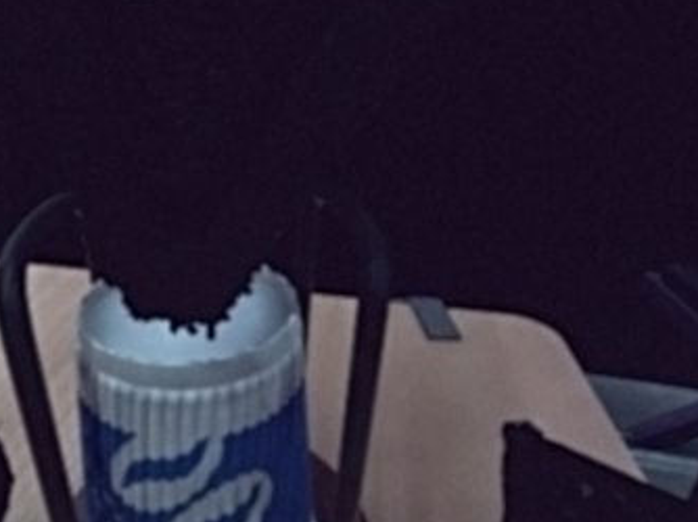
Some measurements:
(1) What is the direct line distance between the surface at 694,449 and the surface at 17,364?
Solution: about 129.2 centimeters
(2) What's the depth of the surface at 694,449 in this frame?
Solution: about 115.2 centimeters
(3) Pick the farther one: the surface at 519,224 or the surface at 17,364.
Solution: the surface at 519,224
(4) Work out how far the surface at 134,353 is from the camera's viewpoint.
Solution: about 10.8 centimeters
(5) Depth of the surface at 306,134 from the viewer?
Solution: about 6.3 centimeters
